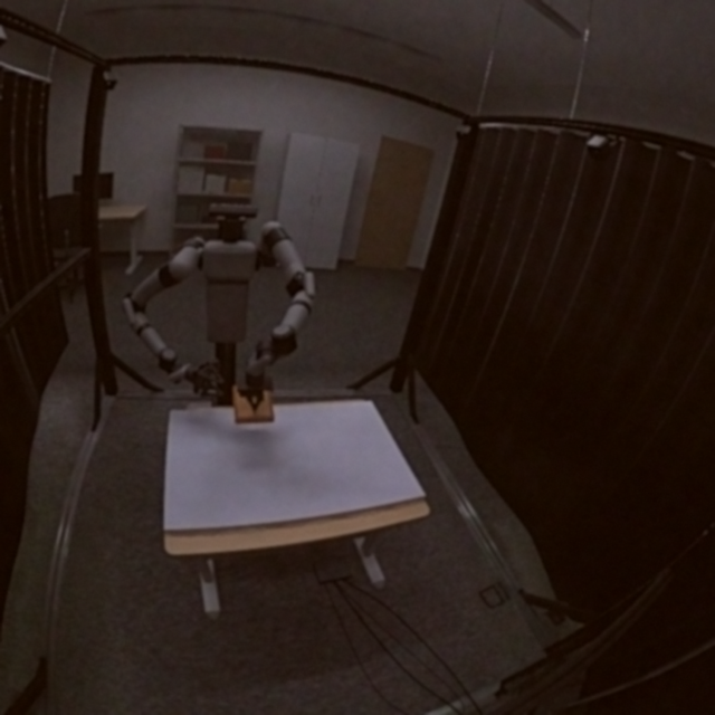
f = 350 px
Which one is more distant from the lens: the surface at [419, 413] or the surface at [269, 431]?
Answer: The surface at [419, 413].
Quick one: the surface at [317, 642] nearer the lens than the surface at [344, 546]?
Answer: Yes.
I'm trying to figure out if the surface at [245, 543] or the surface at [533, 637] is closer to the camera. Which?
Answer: The surface at [245, 543].
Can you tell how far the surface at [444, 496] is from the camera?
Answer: About 1842 mm.
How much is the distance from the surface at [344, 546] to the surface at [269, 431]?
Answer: About 720 mm.
